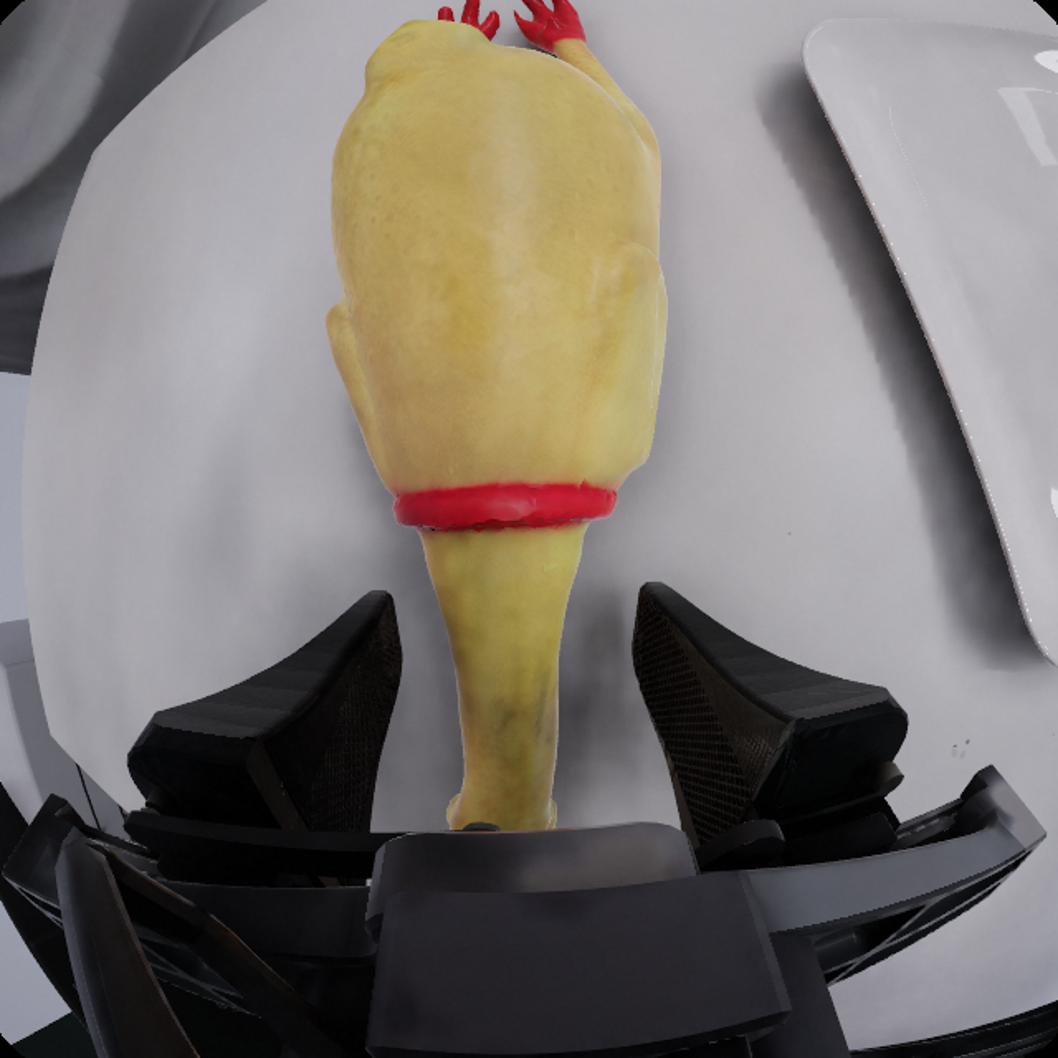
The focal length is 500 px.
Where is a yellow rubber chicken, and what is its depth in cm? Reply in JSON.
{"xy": [480, 290], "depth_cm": 8.2}
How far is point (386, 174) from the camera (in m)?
0.079
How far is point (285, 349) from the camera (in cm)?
18.5
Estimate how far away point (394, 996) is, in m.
0.016
